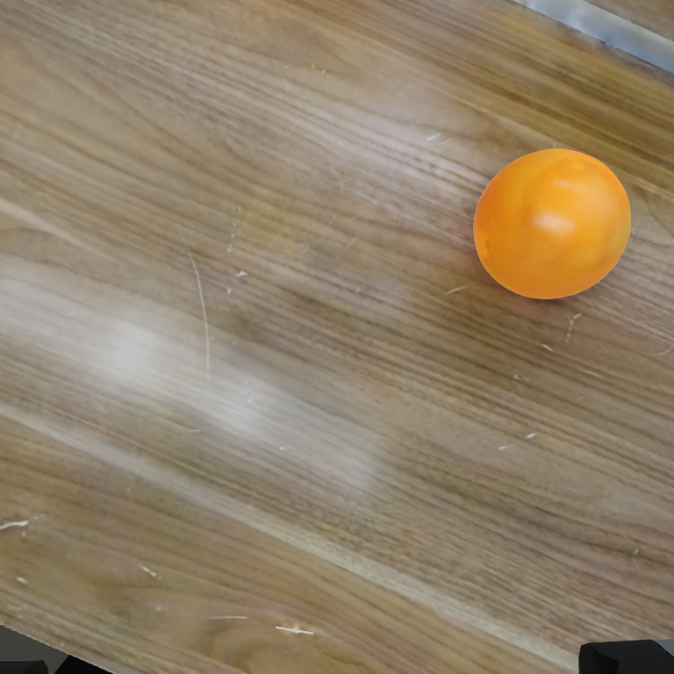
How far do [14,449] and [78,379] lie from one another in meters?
0.054

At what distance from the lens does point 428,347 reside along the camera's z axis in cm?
32.9

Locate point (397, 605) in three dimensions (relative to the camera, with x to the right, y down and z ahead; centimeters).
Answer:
(3.6, 15.8, 32.5)

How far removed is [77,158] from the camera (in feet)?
1.059

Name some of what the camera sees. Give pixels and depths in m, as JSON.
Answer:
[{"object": "orange ball", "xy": [563, 236], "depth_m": 0.258}]

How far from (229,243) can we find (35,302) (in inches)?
4.58

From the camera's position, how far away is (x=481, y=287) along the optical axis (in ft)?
1.087

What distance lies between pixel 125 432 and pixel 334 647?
175 millimetres

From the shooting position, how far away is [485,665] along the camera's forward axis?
1.072ft

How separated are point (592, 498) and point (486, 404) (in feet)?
0.280

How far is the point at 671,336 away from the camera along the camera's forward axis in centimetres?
33.5

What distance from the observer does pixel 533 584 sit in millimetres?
329

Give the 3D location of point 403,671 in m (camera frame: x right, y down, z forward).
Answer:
(0.039, 0.196, 0.325)

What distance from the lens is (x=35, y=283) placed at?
1.051 ft

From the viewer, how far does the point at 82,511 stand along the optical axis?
1.047 ft
